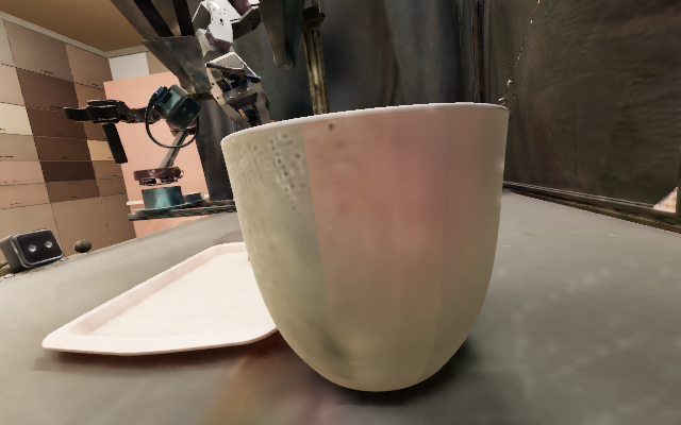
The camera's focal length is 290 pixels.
**Question:** Please tell me the depth of the rectangular tray near (201, 305) as seen from the camera. Answer in millimetres. Leave out the unit.
**Answer:** 221

**Question:** At what distance from the camera does the spot at (6, 325) appear in millimetres? Leave out the unit.
**Answer:** 224

**Question:** Can you tell how far the spot at (215, 335) is from the camera in millimetres? Leave out the unit.
**Answer:** 161

**Question:** Does the spot at (202, 300) lie beyond 370 mm of the camera? Yes or no?
**Answer:** no

